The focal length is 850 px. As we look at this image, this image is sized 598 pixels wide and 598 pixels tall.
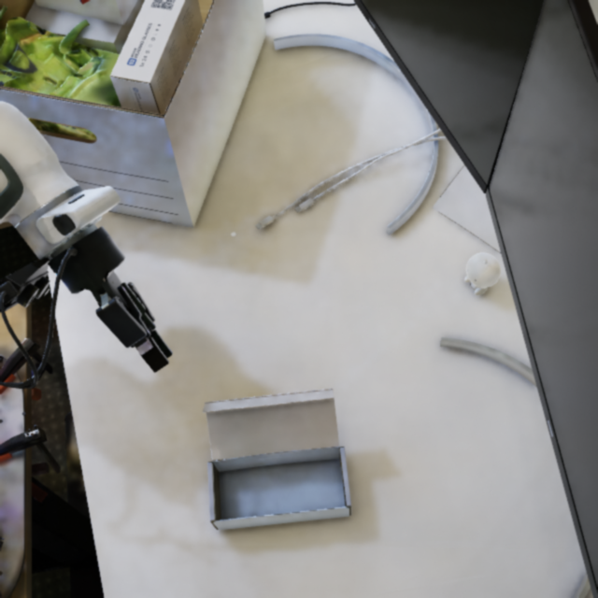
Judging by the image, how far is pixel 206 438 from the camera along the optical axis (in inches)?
44.62

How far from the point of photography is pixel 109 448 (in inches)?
44.69

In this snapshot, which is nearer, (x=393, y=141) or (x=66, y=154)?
(x=66, y=154)

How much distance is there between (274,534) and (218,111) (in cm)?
61.1

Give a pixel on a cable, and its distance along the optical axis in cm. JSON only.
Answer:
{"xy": [307, 204], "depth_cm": 127.6}

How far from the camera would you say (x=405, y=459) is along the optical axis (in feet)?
3.625

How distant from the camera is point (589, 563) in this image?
83.7 cm

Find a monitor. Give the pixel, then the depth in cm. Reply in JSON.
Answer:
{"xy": [459, 76], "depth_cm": 99.1}

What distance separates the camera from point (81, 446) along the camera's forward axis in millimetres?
1139

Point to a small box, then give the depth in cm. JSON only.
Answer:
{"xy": [272, 434], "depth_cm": 106.3}

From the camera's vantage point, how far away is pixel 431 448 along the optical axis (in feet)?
3.639

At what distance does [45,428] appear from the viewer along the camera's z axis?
2.132m

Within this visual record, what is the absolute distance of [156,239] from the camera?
1274 mm

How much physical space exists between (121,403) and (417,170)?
560mm

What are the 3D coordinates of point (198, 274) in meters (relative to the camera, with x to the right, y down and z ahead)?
(-0.147, -0.036, 1.244)

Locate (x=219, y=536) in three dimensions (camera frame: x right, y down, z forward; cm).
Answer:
(-10.1, 30.1, 107.5)

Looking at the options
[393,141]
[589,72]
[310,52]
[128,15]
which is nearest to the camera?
[589,72]

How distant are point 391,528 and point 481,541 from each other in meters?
0.111

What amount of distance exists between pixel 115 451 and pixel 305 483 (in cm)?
25.7

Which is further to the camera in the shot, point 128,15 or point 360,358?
point 128,15
